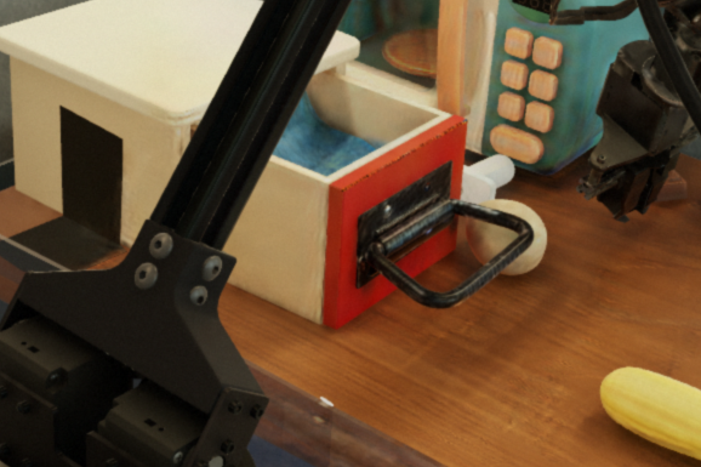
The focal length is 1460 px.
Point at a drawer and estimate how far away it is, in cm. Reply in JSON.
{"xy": [355, 239], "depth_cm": 74.7}
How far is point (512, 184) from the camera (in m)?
0.930
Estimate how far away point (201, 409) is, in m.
0.460
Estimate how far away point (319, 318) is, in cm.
76.0
